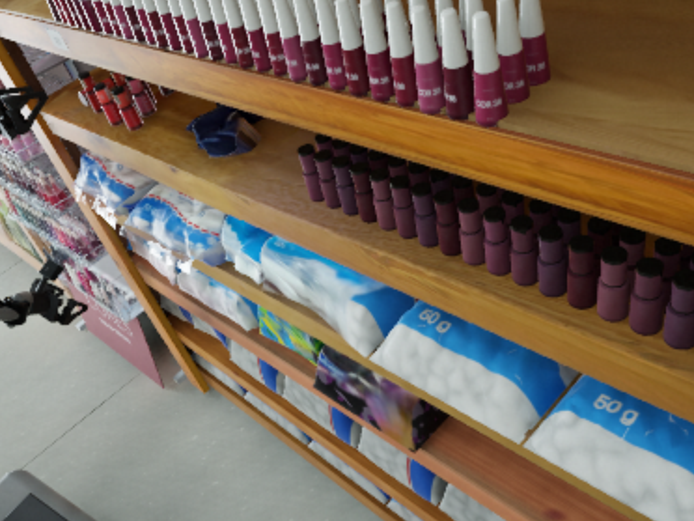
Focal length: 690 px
From where this photo was taken, how far away is the point at 211,346 in metres?
Answer:
1.7m.
From where this photo was taken, how far away is the point at 566,120 in metres?
Answer:
0.5m.
From where this photo was taken, how far away is the point at 334,469 in metres?
Answer:
1.6m.
